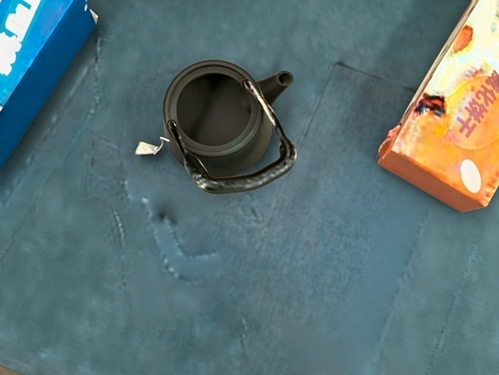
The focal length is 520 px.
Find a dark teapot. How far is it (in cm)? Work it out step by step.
Location: (199, 128)
Opposite edges: (167, 89), (296, 157)
Size in pixels = sqrt((296 - 167)^2 + (157 - 89)^2) = 146 px
Actual size: about 11.7 cm
Depth = focal length * actual size / size in pixels = 520 * 11.7 / 146 = 41.7 cm
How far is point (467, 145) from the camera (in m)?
0.41
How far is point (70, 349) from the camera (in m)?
0.44
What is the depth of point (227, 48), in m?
0.47
